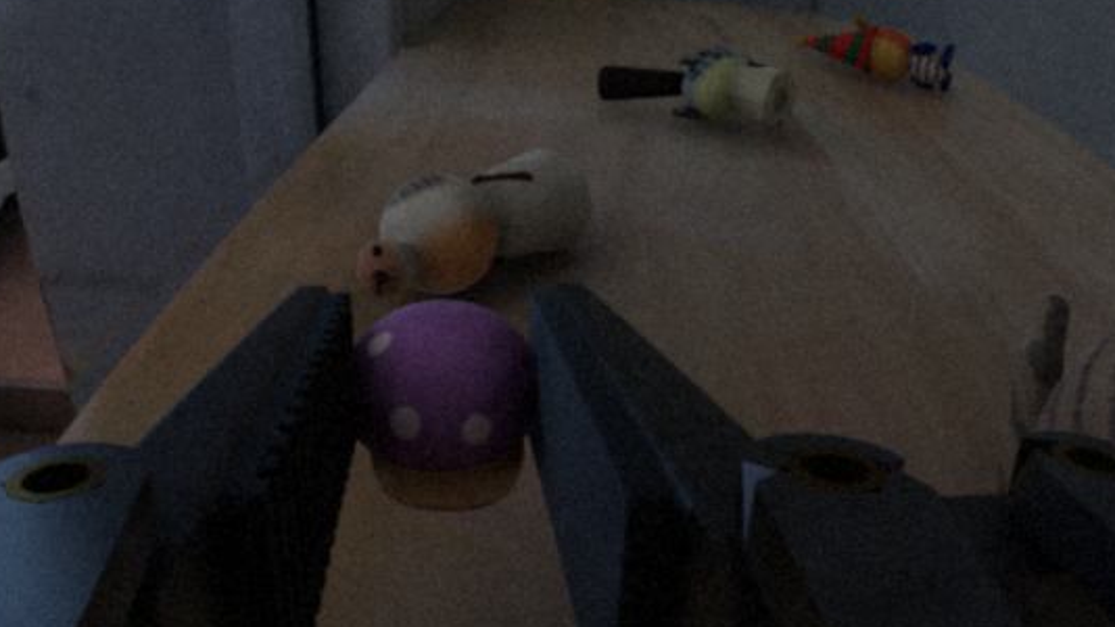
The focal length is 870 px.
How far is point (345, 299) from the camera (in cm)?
10.7
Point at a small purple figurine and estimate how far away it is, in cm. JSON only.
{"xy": [472, 421], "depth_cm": 9.7}
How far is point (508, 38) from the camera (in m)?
0.50
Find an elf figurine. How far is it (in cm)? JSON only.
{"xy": [871, 53], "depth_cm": 43.7}
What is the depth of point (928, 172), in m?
0.31
